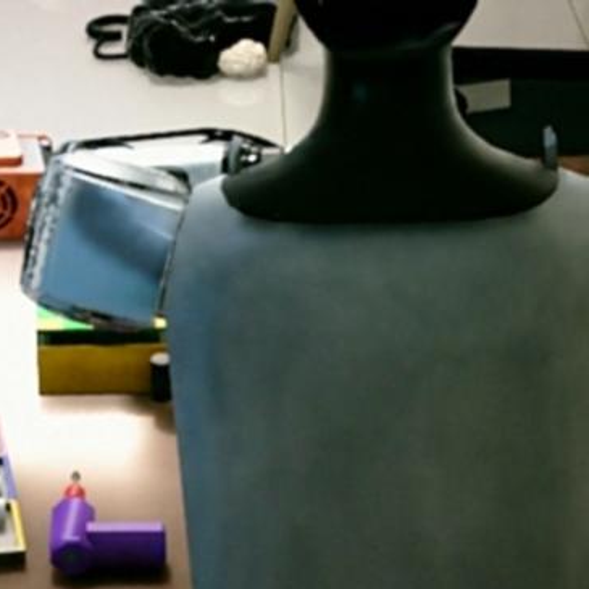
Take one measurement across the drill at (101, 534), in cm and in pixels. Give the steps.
Real size ≈ 7.3 cm
Edges: (50, 534), (165, 534)
Apparent size = 165 − 50 = 115 px
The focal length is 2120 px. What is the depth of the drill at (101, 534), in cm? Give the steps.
Distance from the camera = focal length × real size / apparent size = 2120 × 7.3 / 115 = 134.6 cm
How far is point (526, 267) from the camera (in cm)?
93.3
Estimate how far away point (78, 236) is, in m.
1.012
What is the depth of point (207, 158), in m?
1.199
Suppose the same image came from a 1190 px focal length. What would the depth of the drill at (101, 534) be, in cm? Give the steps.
Distance from the camera = focal length × real size / apparent size = 1190 × 7.3 / 115 = 75.5 cm
